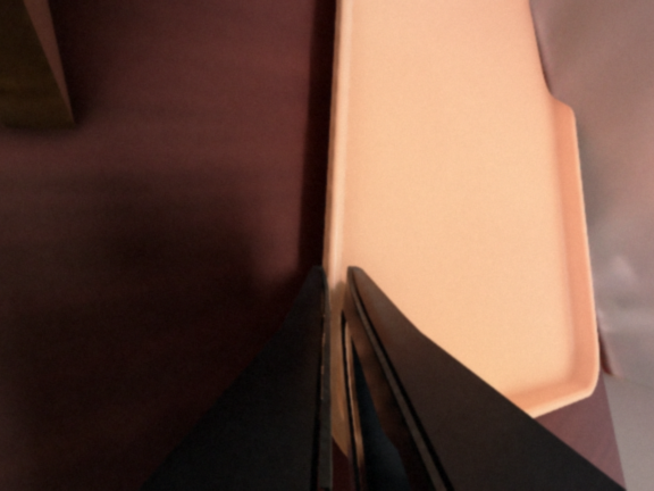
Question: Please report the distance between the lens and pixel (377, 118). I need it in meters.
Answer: 0.115 m.

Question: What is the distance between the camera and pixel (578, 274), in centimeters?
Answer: 20.5 cm.

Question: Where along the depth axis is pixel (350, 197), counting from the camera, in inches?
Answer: 4.0 in.

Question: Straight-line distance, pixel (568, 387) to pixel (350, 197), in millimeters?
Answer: 177 mm.

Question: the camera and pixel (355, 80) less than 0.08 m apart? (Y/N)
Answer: N.

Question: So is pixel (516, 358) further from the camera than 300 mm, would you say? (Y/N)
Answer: N.

